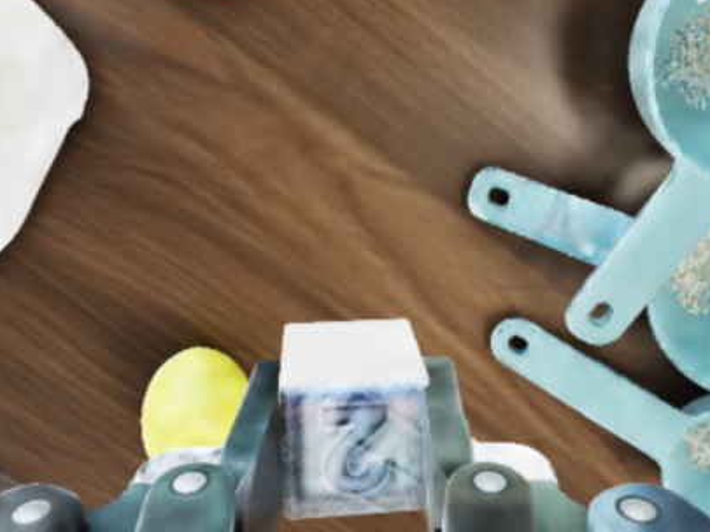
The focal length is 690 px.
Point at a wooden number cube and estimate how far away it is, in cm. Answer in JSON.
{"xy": [342, 385], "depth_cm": 12.2}
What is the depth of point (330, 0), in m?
0.266
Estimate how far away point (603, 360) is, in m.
0.301
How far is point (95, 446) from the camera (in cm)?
31.4
